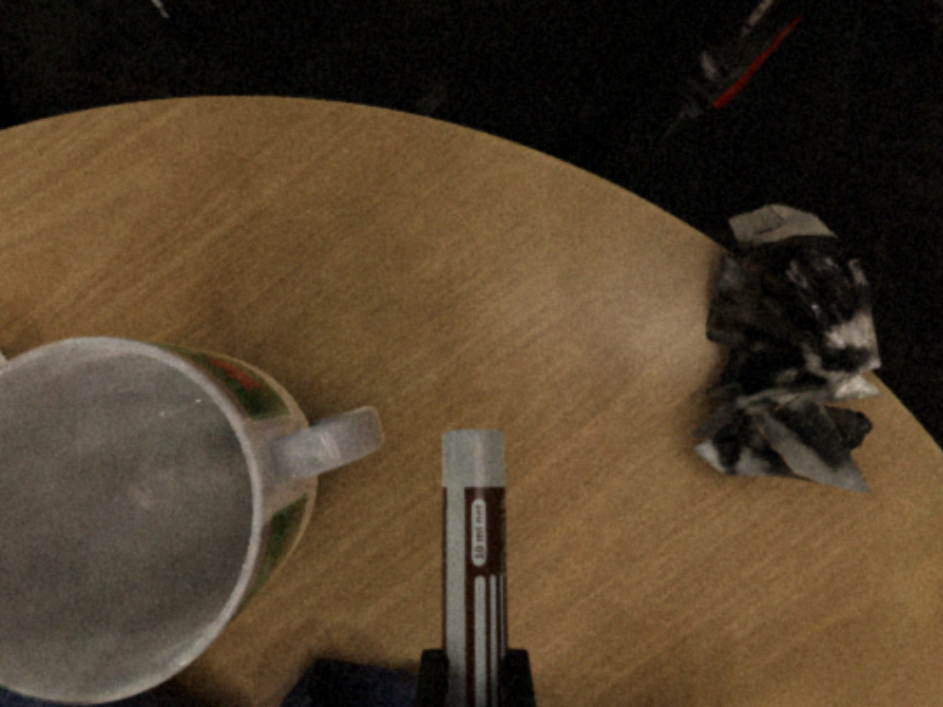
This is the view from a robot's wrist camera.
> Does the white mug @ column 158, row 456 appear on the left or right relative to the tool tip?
left
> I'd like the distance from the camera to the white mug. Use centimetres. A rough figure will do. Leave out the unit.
24
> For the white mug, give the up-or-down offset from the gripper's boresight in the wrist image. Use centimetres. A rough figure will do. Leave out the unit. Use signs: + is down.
-1
